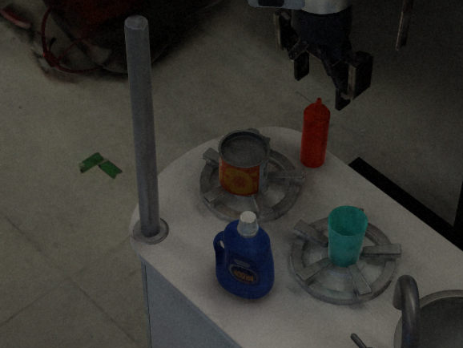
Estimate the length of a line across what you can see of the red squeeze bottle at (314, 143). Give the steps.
Actual size ≈ 3.4 cm
Edge pixels: (301, 142), (326, 144)
Size in pixels = √((326 − 301)² + (144 − 142)²) = 25 px
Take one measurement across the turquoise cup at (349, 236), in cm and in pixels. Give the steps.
Actual size ≈ 4.4 cm
Edge pixels: (328, 236), (364, 236)
Size in pixels = 364 − 328 = 36 px
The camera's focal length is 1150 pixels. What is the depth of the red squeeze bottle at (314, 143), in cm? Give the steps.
Distance = focal length × actual size ÷ size in pixels = 1150 × 3.4 ÷ 25 = 156.4 cm
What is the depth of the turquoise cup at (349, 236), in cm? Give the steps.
Distance = focal length × actual size ÷ size in pixels = 1150 × 4.4 ÷ 36 = 140.6 cm
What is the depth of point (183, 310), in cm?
143.7
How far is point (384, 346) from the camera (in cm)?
135.5
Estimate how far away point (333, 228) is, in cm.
141.7
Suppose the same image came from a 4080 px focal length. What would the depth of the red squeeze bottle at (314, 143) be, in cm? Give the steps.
Distance = focal length × actual size ÷ size in pixels = 4080 × 3.4 ÷ 25 = 554.9 cm
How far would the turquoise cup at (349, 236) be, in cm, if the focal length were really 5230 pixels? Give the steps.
Distance = focal length × actual size ÷ size in pixels = 5230 × 4.4 ÷ 36 = 639.2 cm
